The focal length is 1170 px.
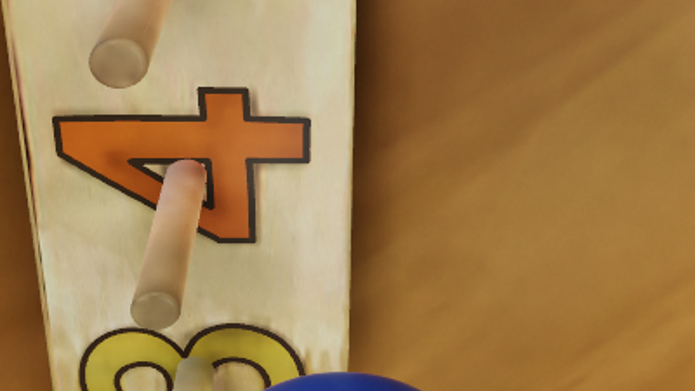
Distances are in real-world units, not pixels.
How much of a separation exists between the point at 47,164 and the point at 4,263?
0.109ft

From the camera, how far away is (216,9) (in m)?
0.180

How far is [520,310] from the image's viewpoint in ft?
0.731

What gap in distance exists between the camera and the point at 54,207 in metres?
0.197

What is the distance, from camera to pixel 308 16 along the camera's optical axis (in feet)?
0.591

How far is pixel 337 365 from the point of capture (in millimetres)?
214

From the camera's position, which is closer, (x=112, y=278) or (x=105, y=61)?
(x=105, y=61)

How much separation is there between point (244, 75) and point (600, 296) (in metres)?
0.083

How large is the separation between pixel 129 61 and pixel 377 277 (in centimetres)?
10.0

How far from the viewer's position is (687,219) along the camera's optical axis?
0.213 m

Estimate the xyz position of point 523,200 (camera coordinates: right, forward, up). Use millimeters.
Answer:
(32, 211, -1)

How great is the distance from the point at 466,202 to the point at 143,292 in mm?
73

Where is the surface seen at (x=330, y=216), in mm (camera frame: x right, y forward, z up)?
(-3, 198, -4)

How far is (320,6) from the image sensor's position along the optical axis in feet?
0.588

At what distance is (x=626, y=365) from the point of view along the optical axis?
0.753ft

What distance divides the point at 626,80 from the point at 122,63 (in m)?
0.101

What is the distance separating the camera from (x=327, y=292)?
0.206 metres

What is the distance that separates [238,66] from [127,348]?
0.196ft

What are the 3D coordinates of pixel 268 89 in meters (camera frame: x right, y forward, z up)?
(-0.013, 0.186, 0.017)
